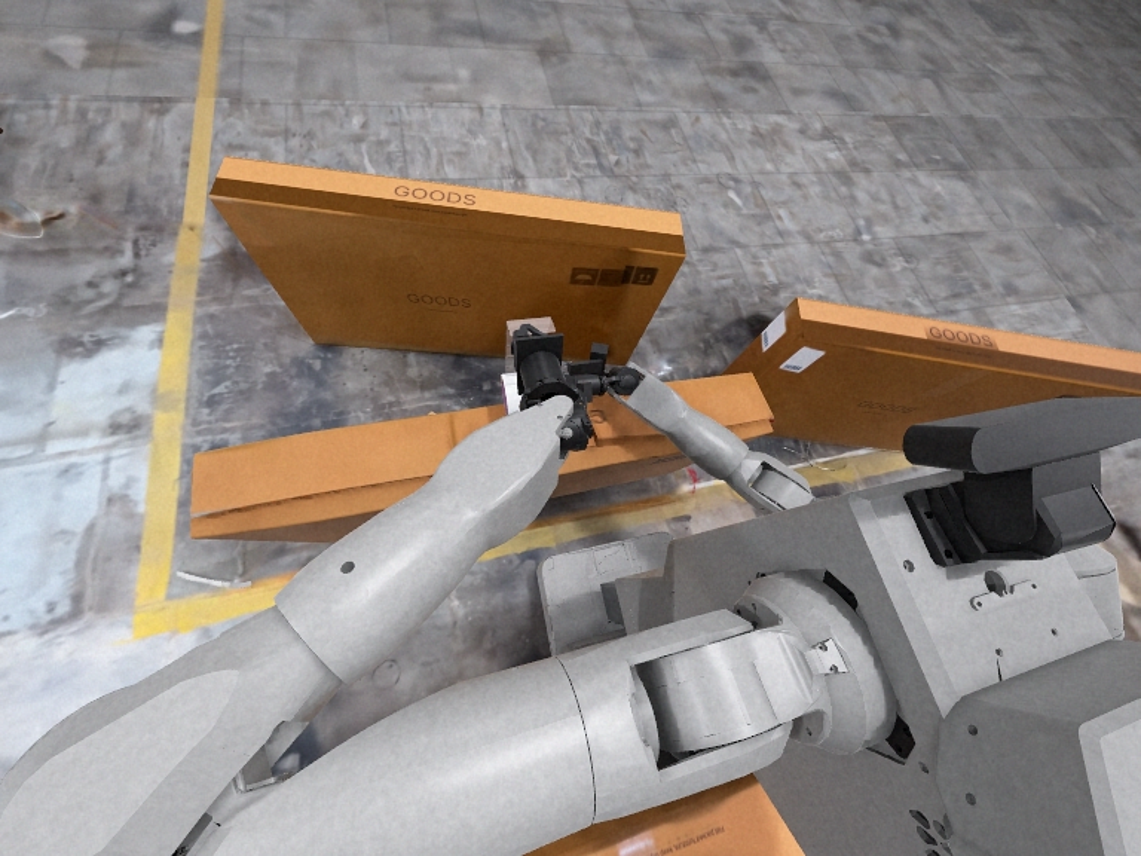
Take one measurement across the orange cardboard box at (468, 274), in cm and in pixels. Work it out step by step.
True size ≈ 139.6 cm
Endpoints: (243, 246), (662, 299)
Apparent size = sqrt((662 - 243)^2 + (299 - 246)^2) = 422 px
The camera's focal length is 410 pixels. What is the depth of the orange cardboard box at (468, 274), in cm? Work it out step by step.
Distance from the camera = focal length * true size / apparent size = 410 * 139.6 / 422 = 135.6 cm
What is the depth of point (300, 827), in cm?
24.2
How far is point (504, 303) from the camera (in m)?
1.543
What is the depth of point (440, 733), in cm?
28.0
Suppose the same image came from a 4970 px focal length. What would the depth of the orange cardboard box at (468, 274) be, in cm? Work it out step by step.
Distance from the camera = focal length * true size / apparent size = 4970 * 139.6 / 422 = 1644.1 cm
